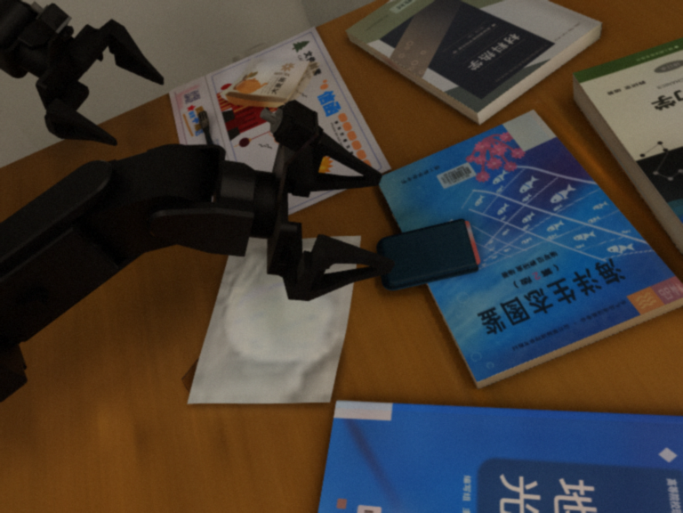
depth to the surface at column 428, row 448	478 mm
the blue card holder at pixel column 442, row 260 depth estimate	569 mm
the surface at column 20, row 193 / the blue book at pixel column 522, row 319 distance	689 mm
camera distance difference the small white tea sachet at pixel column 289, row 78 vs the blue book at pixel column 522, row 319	295 mm
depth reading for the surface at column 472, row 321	530 mm
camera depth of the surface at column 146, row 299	666 mm
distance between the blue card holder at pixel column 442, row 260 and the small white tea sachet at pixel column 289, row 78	379 mm
